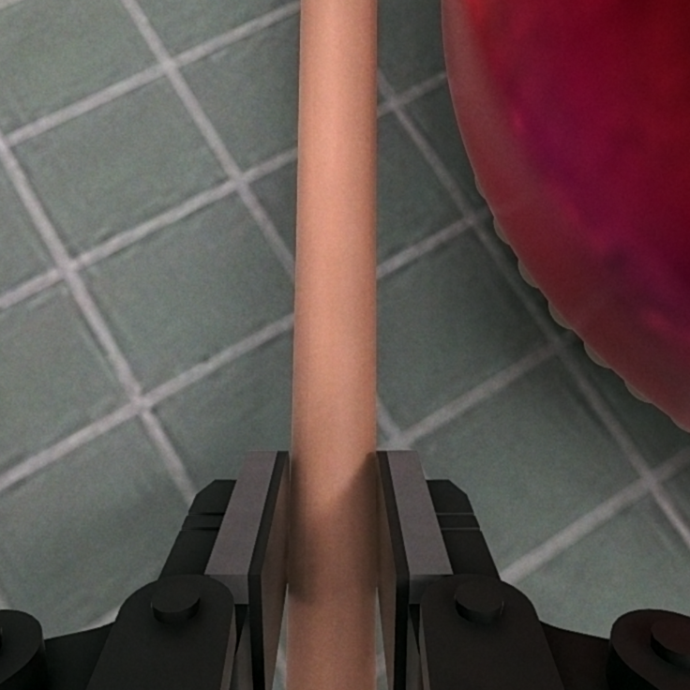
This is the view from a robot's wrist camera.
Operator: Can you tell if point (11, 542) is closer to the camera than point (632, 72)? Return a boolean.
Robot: false
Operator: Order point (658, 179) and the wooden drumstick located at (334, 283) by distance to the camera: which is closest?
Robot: point (658, 179)
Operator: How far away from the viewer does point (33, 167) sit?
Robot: 16.9cm
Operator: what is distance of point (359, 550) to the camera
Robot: 10.6cm
